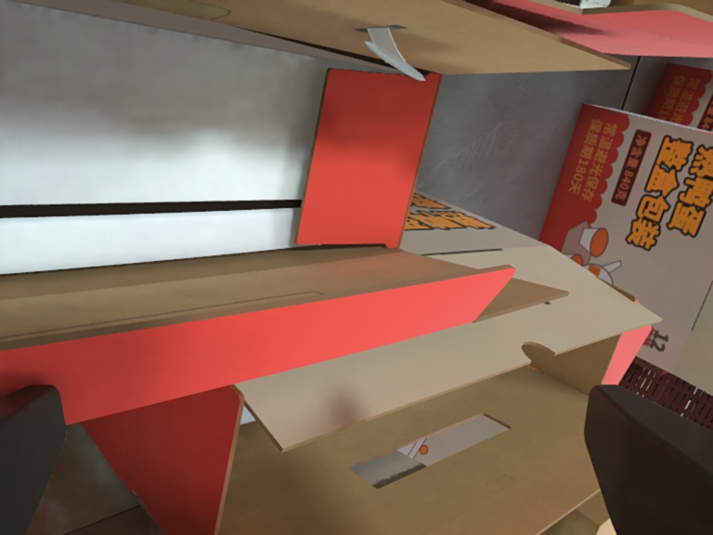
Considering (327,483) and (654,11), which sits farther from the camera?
(327,483)

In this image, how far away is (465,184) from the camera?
0.703 m

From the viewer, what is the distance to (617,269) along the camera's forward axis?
79.4 centimetres

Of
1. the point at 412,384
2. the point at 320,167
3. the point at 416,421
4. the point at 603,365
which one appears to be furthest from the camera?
the point at 603,365

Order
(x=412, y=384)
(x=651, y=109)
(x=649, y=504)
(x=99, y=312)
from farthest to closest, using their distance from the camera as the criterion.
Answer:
1. (x=651, y=109)
2. (x=412, y=384)
3. (x=99, y=312)
4. (x=649, y=504)

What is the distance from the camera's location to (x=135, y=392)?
0.119 metres

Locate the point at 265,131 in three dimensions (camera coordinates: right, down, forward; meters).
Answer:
(-0.034, -0.051, 0.238)

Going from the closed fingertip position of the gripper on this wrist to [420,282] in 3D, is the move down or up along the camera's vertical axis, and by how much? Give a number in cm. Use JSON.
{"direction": "up", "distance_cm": 2.0}

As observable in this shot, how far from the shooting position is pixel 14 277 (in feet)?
0.642

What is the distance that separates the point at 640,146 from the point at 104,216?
707 mm

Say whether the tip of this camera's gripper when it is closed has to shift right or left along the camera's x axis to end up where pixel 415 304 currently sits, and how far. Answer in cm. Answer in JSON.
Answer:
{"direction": "right", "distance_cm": 2.0}

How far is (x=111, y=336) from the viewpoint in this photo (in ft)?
0.334

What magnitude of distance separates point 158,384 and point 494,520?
0.184 m

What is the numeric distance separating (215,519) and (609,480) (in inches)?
5.26

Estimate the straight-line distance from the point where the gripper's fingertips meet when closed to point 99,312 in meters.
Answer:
0.100

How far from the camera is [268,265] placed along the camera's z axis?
251 mm

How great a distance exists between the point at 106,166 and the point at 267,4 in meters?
0.078

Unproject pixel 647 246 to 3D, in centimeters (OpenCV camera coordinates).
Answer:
(35.3, -2.5, 76.4)

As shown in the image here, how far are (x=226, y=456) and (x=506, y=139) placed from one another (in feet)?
2.013

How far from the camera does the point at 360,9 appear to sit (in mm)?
162

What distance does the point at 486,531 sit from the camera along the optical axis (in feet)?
0.818

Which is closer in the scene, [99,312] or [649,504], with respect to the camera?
[649,504]

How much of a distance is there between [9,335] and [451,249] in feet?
0.759

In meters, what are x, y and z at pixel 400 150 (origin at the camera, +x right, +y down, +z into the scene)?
(0.019, -0.052, 0.278)

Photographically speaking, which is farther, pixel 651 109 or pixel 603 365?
pixel 651 109

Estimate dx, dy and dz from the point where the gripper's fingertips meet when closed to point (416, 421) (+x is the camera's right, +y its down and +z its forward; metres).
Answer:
(0.037, 0.057, 0.228)

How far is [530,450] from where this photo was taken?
0.319 meters
